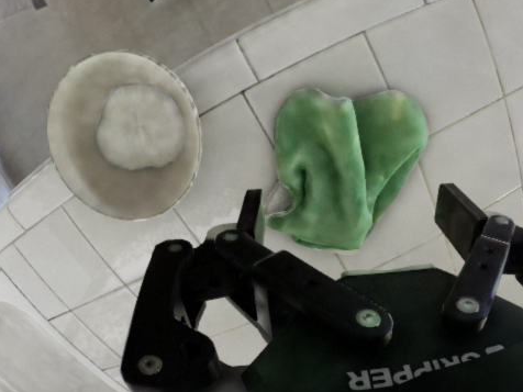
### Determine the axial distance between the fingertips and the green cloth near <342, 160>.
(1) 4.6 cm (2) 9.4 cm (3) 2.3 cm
2

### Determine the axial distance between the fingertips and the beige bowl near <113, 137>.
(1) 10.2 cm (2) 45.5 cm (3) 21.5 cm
1

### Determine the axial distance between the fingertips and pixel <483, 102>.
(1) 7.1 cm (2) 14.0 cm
2

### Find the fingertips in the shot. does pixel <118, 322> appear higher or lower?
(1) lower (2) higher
1

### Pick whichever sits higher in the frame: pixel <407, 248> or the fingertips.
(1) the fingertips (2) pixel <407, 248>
1

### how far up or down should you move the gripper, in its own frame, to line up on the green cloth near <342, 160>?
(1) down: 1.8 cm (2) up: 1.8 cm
1

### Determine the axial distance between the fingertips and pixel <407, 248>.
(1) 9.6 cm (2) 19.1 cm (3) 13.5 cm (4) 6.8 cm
3

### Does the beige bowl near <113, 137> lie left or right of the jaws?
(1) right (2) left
2

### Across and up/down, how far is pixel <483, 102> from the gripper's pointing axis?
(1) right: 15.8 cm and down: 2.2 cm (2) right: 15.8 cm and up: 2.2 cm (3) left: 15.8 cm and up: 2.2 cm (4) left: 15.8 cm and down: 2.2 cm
2

